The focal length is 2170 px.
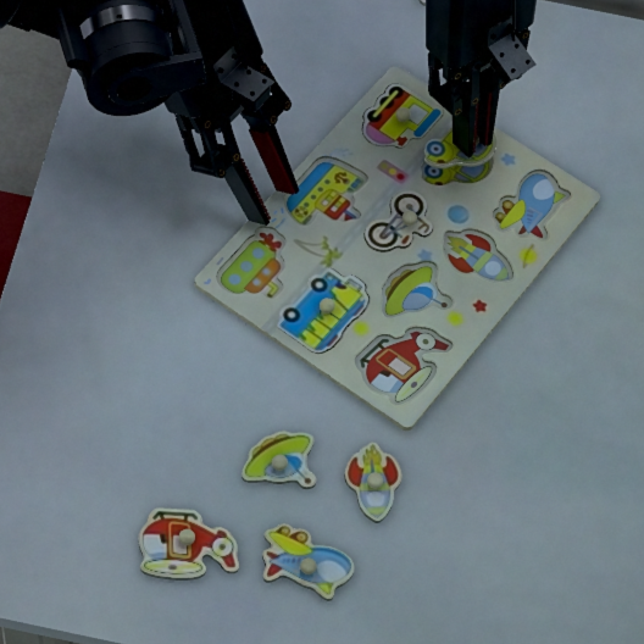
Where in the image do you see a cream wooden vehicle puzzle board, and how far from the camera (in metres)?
(472, 236), 1.901 metres

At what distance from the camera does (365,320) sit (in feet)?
6.055

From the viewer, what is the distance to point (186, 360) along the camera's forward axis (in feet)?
5.971

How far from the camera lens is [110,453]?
177.1cm

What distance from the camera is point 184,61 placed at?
147.7 centimetres

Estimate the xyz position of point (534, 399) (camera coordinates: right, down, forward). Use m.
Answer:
(0.179, 0.065, 1.827)

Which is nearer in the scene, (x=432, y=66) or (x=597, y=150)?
(x=432, y=66)

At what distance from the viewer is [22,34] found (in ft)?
9.495

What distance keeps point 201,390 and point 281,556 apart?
16.4 centimetres

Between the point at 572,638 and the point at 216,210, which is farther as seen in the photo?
the point at 216,210

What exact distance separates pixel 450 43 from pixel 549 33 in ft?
0.981

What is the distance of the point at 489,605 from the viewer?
5.676ft

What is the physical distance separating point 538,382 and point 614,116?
29.2 cm

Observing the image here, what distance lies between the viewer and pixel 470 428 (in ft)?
5.934

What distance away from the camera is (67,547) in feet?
5.665

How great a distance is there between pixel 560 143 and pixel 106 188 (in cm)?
41.1

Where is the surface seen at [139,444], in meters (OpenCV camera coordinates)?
(-0.149, 0.100, 1.777)
